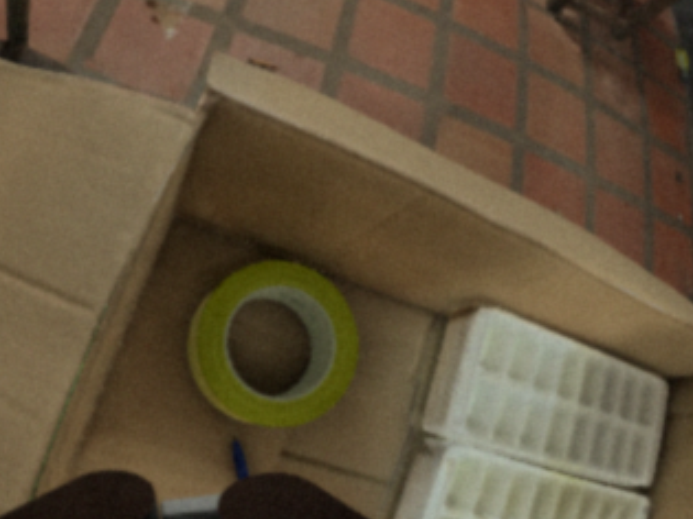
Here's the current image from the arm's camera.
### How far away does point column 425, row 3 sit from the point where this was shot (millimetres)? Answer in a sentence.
The distance from the camera to point column 425, row 3 is 1519 mm.

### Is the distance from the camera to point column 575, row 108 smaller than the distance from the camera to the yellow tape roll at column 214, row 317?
no

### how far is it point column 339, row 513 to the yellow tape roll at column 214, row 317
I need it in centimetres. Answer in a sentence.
The distance separating point column 339, row 513 and the yellow tape roll at column 214, row 317 is roughly 27.7 cm.

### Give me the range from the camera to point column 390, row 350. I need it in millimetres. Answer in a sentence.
The estimated depth of point column 390, row 350 from the camera is 464 mm.

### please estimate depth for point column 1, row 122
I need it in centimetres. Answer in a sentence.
The z-distance from the camera to point column 1, row 122 is 26.0 cm.

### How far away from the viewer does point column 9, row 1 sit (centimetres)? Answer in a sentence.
From where the picture was taken, point column 9, row 1 is about 35.2 cm away.

